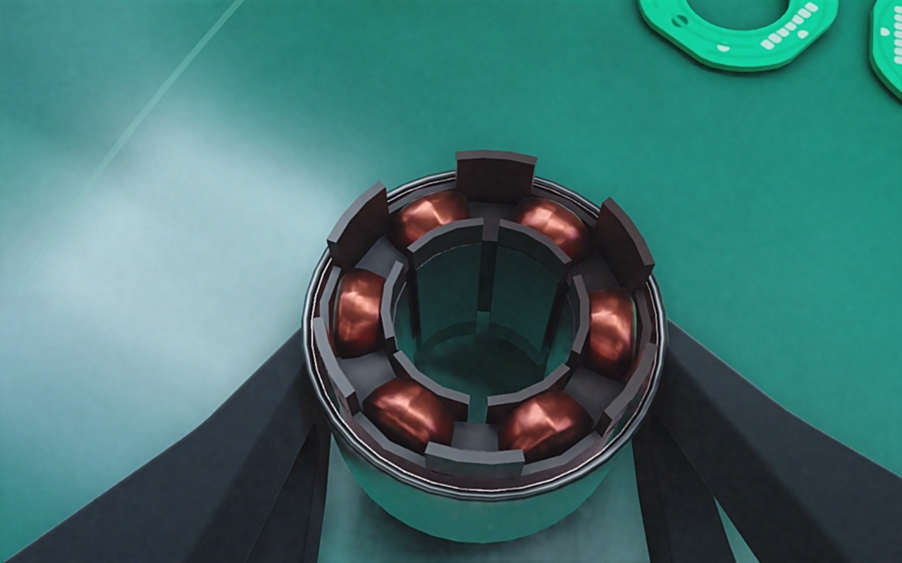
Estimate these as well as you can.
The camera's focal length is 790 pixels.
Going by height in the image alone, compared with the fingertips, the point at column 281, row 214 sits higher.
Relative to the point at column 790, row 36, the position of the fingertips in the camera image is lower.
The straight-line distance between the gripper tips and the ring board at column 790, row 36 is 10.6 centimetres.
